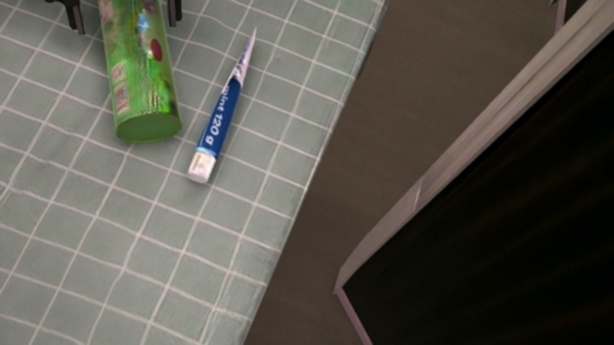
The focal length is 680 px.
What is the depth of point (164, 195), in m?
0.716
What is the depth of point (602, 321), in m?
0.693
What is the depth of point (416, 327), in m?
1.132
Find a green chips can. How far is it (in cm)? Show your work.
Pixel: (133, 101)
Edges: (108, 73), (171, 65)
Apparent size = √((171 − 108)² + (73 − 65)²) = 64 px
True size ≈ 6.5 cm
Depth = focal length × true size / apparent size = 680 × 6.5 / 64 = 69.1 cm
